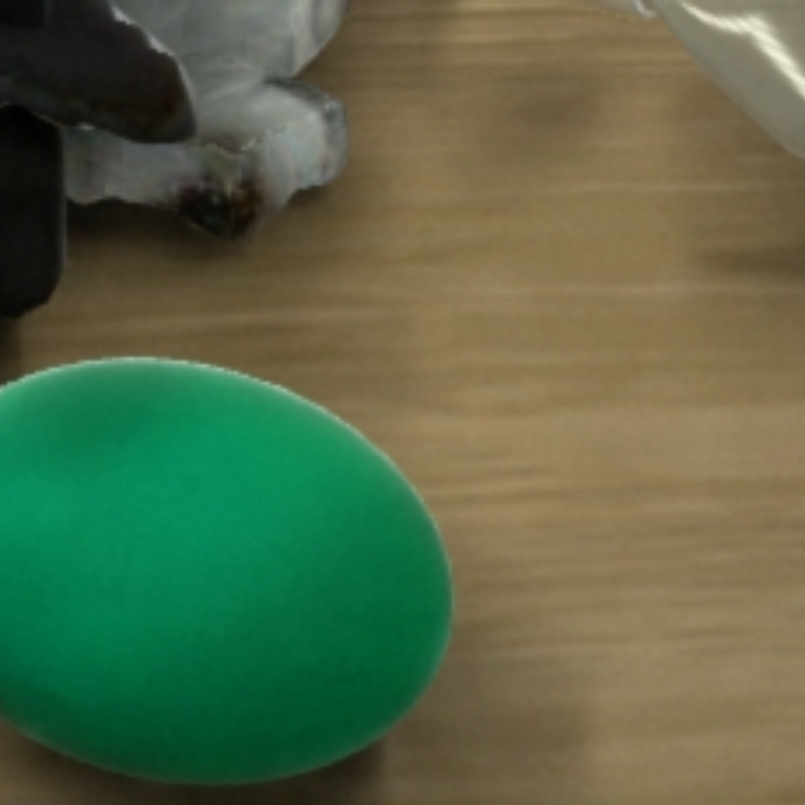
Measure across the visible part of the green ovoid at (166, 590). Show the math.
Physical size ≈ 5.3 cm
Edges: (107, 769), (239, 374)
Size in pixels = √((239 − 107)² + (769 − 374)²) = 416 px
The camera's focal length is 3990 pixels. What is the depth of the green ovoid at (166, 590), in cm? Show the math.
Depth = focal length × physical size ÷ size in pixels = 3990 × 5.3 ÷ 416 = 50.8 cm
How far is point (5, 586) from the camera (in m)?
0.491
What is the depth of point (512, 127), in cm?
64.3
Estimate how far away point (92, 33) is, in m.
0.560
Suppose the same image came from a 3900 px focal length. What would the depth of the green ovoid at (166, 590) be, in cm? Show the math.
Depth = focal length × physical size ÷ size in pixels = 3900 × 5.3 ÷ 416 = 49.7 cm
